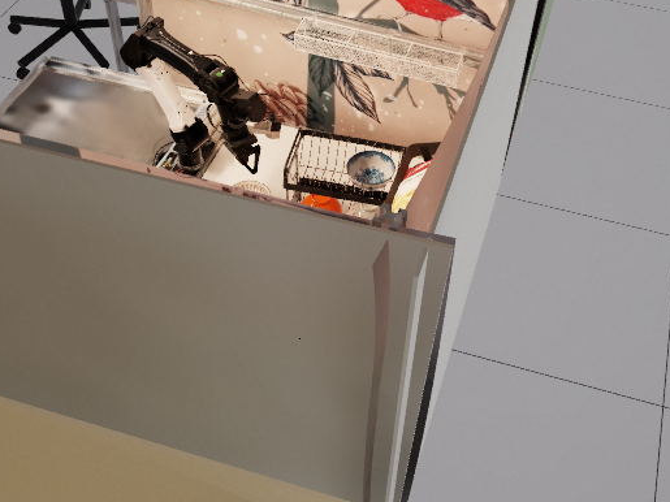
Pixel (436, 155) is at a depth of 4 ft.
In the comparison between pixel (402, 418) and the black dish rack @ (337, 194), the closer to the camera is pixel (402, 418).
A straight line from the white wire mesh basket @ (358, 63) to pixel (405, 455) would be 4 ft long.
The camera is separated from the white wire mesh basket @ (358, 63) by 8 ft.
